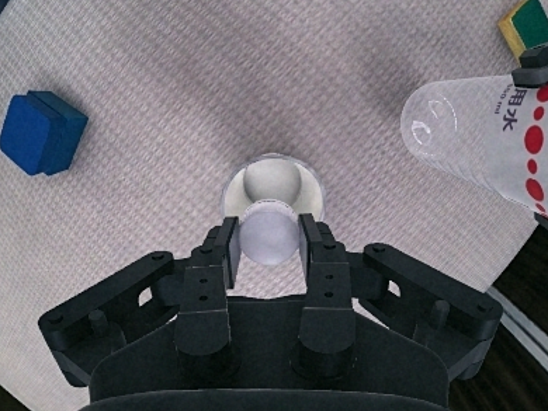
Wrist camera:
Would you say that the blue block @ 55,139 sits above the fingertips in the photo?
Yes.
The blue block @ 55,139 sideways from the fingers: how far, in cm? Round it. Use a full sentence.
Compared with the fingertips, the blue block @ 55,139 sits off to the side by 19 cm to the left.
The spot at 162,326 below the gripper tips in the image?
Yes.
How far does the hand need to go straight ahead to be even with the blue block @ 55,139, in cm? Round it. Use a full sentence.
Ignoring sideways offset, the blue block @ 55,139 is ahead of the fingertips along the tool axis by 8 cm.
